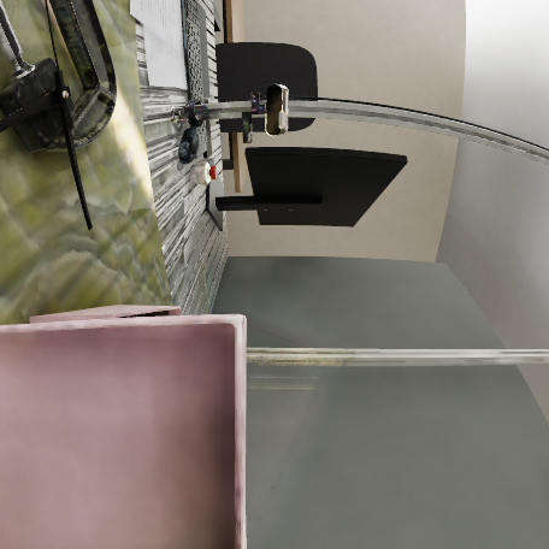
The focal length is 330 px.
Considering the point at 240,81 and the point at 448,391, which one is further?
the point at 240,81

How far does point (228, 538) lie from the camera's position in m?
0.081

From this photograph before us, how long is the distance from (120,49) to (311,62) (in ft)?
4.415

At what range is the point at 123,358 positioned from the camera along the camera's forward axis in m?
0.086

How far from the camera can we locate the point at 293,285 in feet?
3.270

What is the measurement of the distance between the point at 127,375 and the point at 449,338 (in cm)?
87.7

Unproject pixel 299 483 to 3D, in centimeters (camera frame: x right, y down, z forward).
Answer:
(4.4, 34.1, 46.5)

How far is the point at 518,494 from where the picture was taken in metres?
0.396

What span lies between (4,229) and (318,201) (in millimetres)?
767

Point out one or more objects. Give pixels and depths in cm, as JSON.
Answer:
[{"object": "black keyboard", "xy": [192, 24], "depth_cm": 52.6}, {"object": "black clock", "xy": [45, 105], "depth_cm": 16.2}, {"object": "computer screen", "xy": [322, 187], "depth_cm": 79.5}]

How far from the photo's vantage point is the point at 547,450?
0.464 metres

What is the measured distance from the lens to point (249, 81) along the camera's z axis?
1.357 m

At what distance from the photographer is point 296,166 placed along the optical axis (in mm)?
683

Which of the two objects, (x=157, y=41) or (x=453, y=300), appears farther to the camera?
(x=453, y=300)

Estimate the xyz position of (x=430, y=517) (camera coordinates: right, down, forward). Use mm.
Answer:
(267, 382, 392)

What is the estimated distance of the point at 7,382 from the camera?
0.082 meters

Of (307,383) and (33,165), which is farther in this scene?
(307,383)

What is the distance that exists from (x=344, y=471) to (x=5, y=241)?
56.6 centimetres
